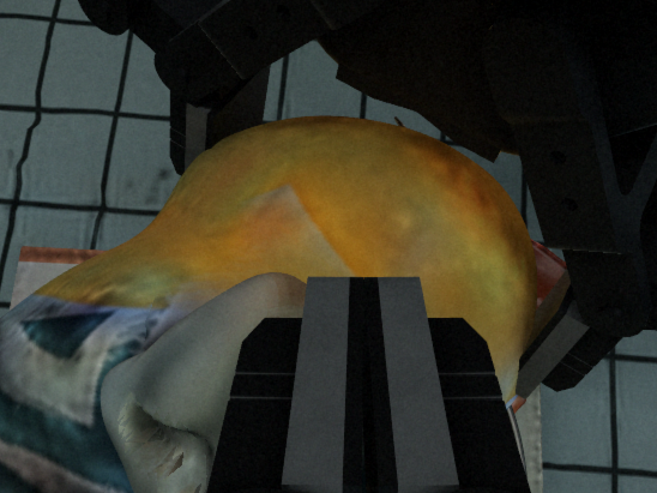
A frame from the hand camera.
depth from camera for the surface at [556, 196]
0.122 m.
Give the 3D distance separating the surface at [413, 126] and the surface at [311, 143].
0.221 m.
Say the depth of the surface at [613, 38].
0.106 m.
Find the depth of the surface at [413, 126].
0.371 m.
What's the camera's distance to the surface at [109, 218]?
0.358 m.
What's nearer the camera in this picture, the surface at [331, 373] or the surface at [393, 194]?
The surface at [331, 373].
